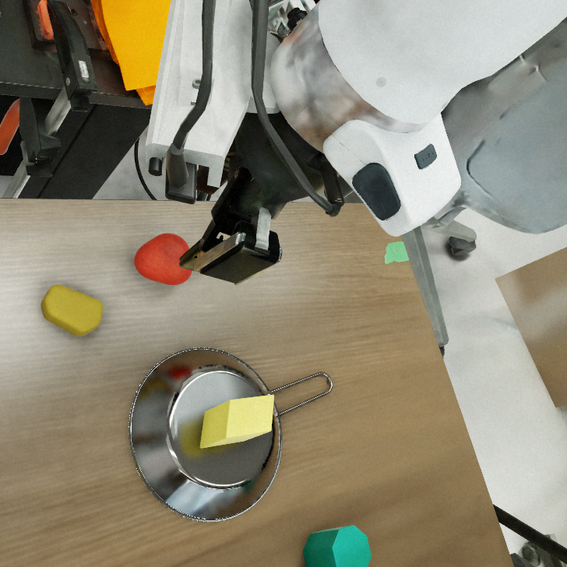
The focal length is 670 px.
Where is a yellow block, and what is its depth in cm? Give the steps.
Position in the image: (214, 433)
Edge pixels: (202, 426), (272, 414)
Span in the image = sqrt((272 - 202)^2 + (426 - 414)^2) = 71 px
Actual span ≈ 5.4 cm
Depth = focal length * actual span / span in the image = 670 * 5.4 / 71 = 51.0 cm
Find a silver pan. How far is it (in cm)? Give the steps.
Position in the image: (228, 490)
Edge pixels: (161, 502), (249, 366)
Span in the image = sqrt((249 - 161)^2 + (502 - 366)^2) = 162 px
Actual span ≈ 12.8 cm
Depth = focal length * actual span / span in the image = 670 * 12.8 / 162 = 52.9 cm
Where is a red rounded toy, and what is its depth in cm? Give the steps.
Position in the image: (166, 258)
Edge pixels: (159, 234), (165, 284)
Span in the image = sqrt((165 - 159)^2 + (284 - 234)^2) = 50 px
Actual span ≈ 4.1 cm
Depth = focal length * actual span / span in the image = 670 * 4.1 / 50 = 54.9 cm
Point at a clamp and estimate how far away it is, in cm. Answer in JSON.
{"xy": [35, 118], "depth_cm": 60.7}
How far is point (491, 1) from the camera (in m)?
0.278
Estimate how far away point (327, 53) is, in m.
0.330
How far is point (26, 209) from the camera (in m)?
0.523
